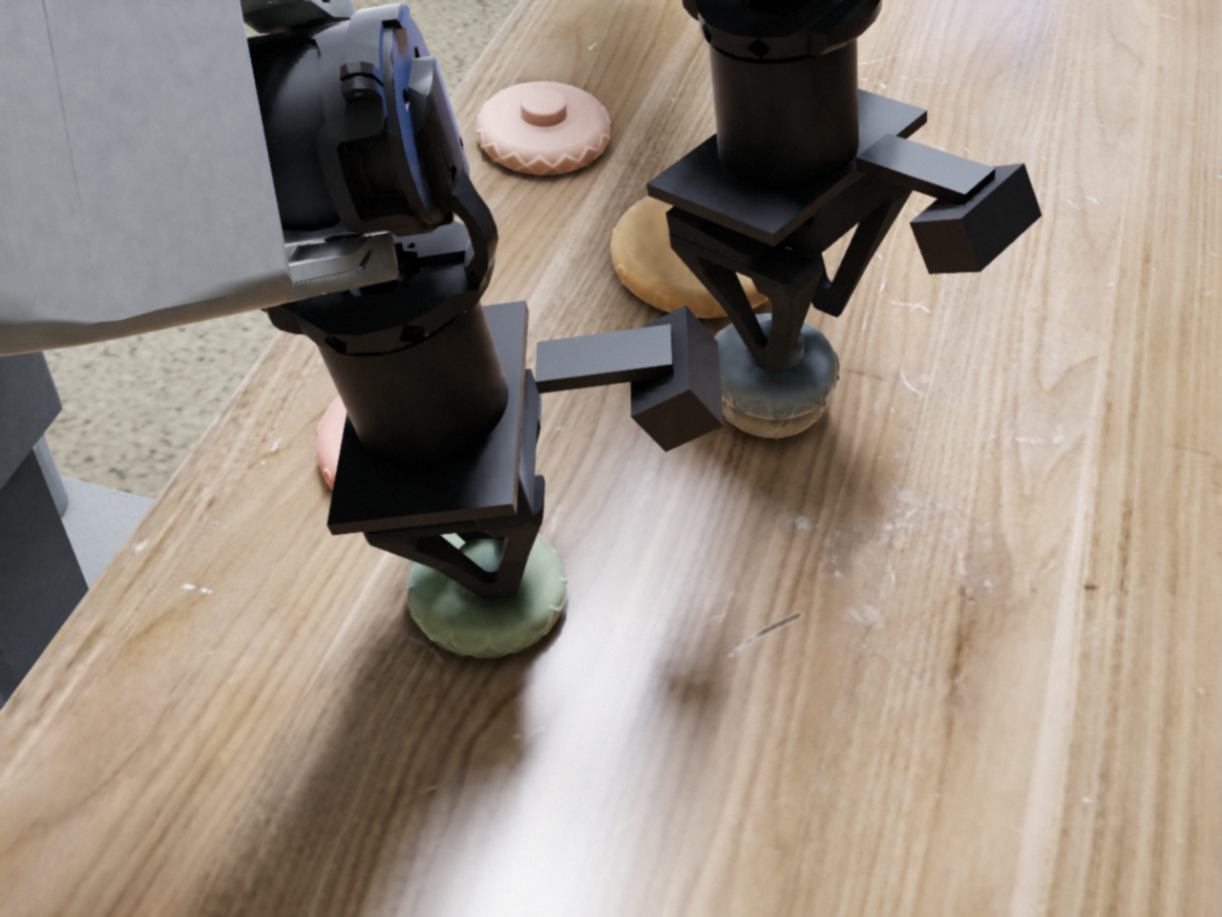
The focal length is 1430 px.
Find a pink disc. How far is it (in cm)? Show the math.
Position in the image: (546, 141)
Edges: (475, 127), (610, 127)
Size in pixels = 610 − 475 = 135 px
Real size ≈ 7.6 cm
Distance from the camera = focal length × real size ÷ size in pixels = 1430 × 7.6 ÷ 135 = 80.5 cm
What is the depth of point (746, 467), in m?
0.660
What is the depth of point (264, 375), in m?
0.690
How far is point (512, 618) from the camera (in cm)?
57.8
